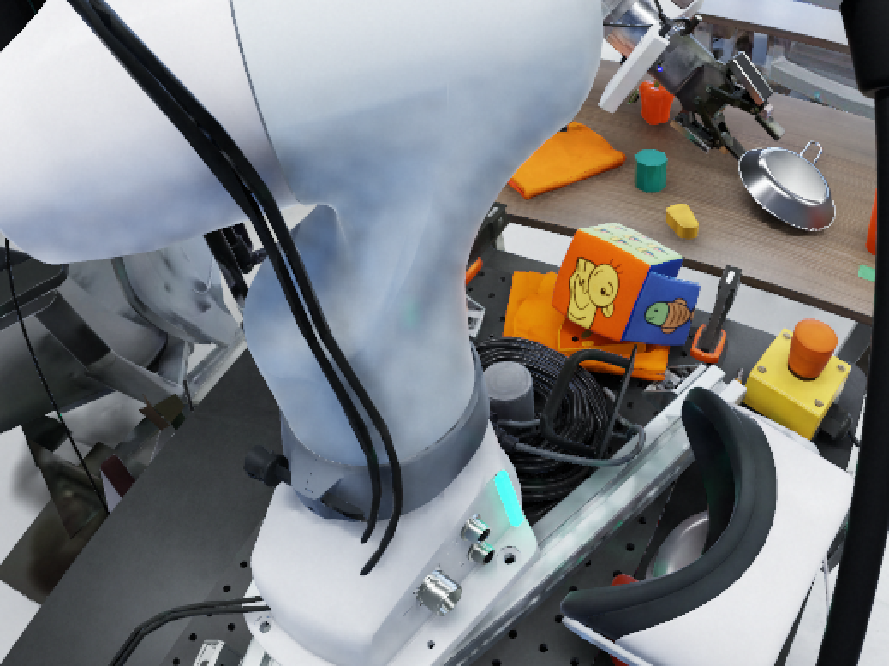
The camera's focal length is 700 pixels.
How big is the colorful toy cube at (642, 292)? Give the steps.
Real size ~ 12.6 cm
Endpoints: (561, 260), (693, 313)
Apparent size = sqrt((693 - 561)**2 + (313 - 260)**2) = 142 px
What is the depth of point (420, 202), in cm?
24.0
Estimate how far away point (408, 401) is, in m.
0.330
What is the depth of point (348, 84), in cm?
19.9
